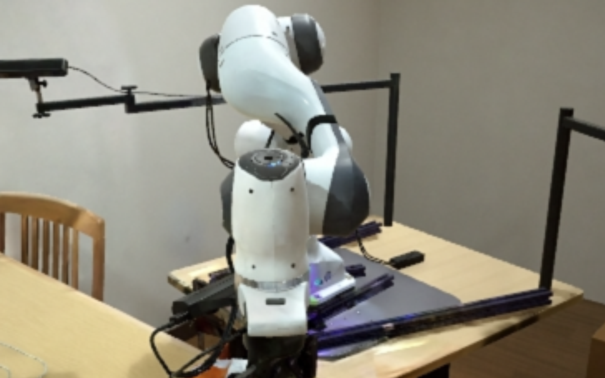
What's the camera depth reading for pixel <37, 49>? Answer in feet.
Around 6.7 feet.
What's the camera depth reading for pixel <293, 260>? Answer in feet.
Around 2.5 feet.
What's the camera depth reading for pixel <80, 310>? Answer in feet.
Around 4.7 feet.
What's the camera depth reading for pixel <110, 318>? Answer in feet.
Around 4.6 feet.
What's the camera depth reading for pixel <560, 115>? Answer in feet.
Around 5.2 feet.
What's the camera depth reading for pixel <30, 340>? Answer in feet.
Around 4.3 feet.
How far away does pixel <148, 45> sit from the point where this was shot? Answer in feet.
It's about 7.9 feet away.
